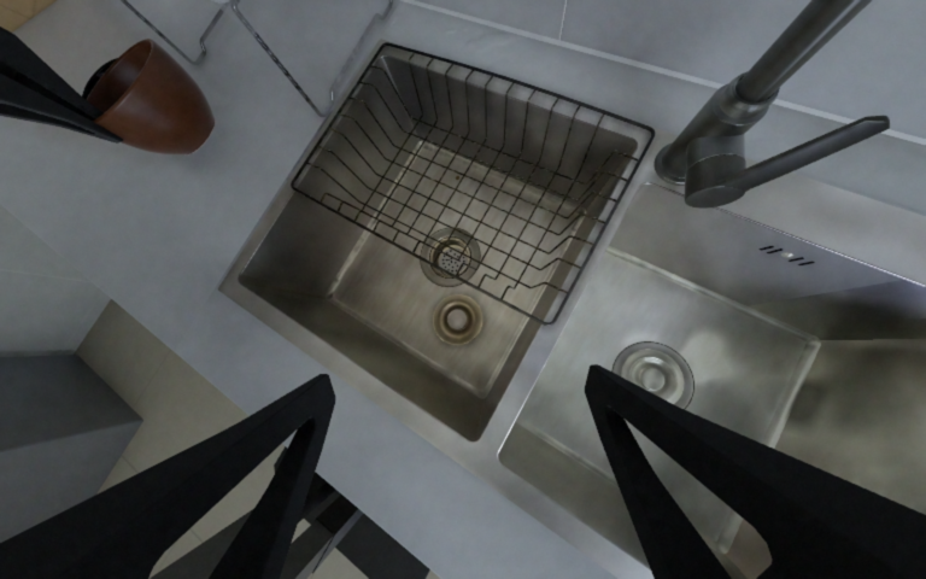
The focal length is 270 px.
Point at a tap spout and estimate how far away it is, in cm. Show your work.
Pixel: (771, 69)
Opposite edges: (786, 28), (812, 56)
Size in the image = sqrt((812 - 786)^2 + (56 - 28)^2) = 38 px
Real size ≈ 2.4 cm
Depth = focal length * real size / size in the image = 270 * 2.4 / 38 = 17.1 cm
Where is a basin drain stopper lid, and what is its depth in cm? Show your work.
Pixel: (463, 314)
Opposite edges: (433, 319), (483, 319)
Size in the image = 483 - 433 = 50 px
Real size ≈ 8.8 cm
Depth = focal length * real size / size in the image = 270 * 8.8 / 50 = 47.5 cm
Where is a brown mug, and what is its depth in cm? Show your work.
Pixel: (144, 80)
Opposite edges: (123, 139), (188, 73)
Size in the image = sqrt((188 - 123)^2 + (139 - 73)^2) = 93 px
Real size ≈ 9.1 cm
Depth = focal length * real size / size in the image = 270 * 9.1 / 93 = 26.4 cm
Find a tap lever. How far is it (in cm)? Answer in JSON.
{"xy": [731, 173], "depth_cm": 22.2}
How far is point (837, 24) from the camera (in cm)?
15.4
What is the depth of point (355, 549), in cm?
83.9
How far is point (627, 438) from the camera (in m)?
0.089
